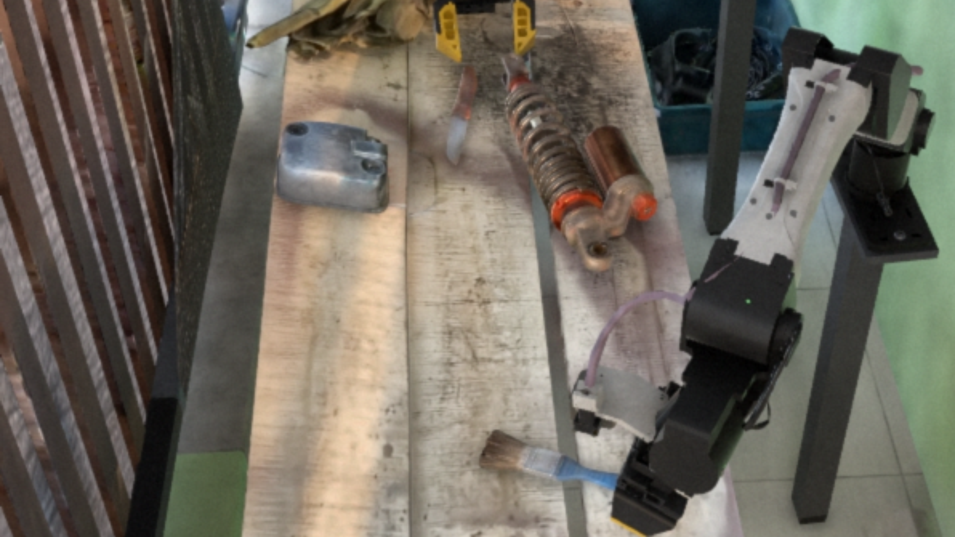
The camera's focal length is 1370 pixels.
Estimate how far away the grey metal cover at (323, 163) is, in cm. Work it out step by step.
Real size: about 11.2 cm
Edge pixels: (277, 158), (387, 172)
Size in the image = sqrt((387 - 277)^2 + (172 - 158)^2) = 111 px
Depth = focal length * real size / size in the image = 1370 * 11.2 / 111 = 138.2 cm
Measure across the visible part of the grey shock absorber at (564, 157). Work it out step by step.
Real size: about 11.4 cm
Edge pixels: (531, 176), (618, 128)
Size in the image = sqrt((618 - 531)^2 + (176 - 128)^2) = 99 px
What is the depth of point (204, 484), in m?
1.622
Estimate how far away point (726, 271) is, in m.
1.027
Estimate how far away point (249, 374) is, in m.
1.740
